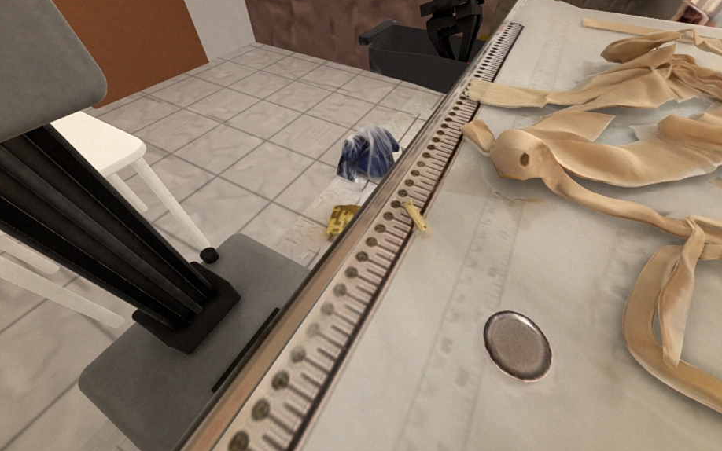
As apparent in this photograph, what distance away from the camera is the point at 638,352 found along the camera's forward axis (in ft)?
0.323

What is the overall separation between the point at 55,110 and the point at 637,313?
368mm

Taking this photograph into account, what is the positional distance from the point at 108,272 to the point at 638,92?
0.629 m

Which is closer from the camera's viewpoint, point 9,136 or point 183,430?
point 9,136

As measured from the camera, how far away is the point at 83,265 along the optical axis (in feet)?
1.173

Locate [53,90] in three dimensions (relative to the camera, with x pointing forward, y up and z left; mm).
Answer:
(193, 95, 215)

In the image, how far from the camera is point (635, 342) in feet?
0.328

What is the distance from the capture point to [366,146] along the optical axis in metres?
1.172

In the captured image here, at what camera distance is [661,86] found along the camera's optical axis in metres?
0.211

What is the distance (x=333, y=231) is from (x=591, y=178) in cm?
90.6

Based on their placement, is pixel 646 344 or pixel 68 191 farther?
pixel 68 191

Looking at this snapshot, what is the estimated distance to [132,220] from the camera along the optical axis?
38.5 centimetres

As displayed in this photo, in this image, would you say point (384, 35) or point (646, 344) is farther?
point (384, 35)

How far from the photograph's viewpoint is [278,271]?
2.403ft

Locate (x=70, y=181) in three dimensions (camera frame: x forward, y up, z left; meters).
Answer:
(0.323, 0.053, 0.337)

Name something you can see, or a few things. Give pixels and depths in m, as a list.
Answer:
- looped strap [643, 291]: 0.111 m
- flat tan strip [643, 29]: 0.342 m
- long beige strap [672, 305]: 0.100 m
- wide beige fabric strip [629, 160]: 0.157 m
- beige fabric strap [519, 137]: 0.139 m

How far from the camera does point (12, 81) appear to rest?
0.177 metres

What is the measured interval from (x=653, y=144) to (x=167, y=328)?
759 mm
